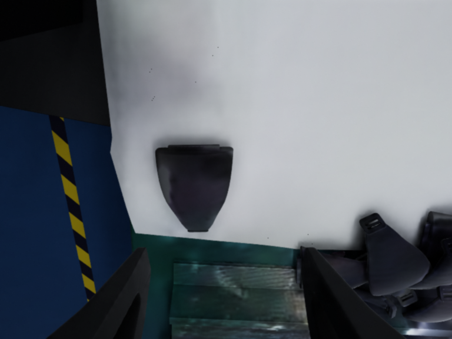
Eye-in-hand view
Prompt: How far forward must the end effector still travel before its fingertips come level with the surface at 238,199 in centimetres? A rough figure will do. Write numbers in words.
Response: Eight centimetres

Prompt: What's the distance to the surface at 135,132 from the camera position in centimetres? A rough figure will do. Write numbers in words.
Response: Seventeen centimetres

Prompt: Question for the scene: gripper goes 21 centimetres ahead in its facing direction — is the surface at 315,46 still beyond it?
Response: Nope

